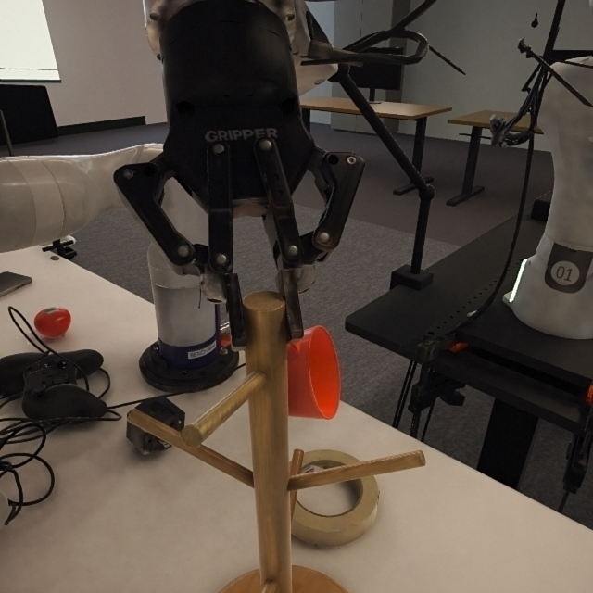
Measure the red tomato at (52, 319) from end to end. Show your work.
Real span ≈ 5.6 cm
Opposite edges: (52, 306), (52, 338)
Span in pixels = 338 - 306 = 32 px
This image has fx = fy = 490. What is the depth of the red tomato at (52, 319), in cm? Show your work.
Depth = focal length · real span / span in pixels = 490 · 5.6 / 32 = 85.8 cm
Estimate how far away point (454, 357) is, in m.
0.792
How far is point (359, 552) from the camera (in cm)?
51.9
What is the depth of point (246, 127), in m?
0.267
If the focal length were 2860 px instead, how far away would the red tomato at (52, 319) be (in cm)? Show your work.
Depth = focal length · real span / span in pixels = 2860 · 5.6 / 32 = 500.5 cm
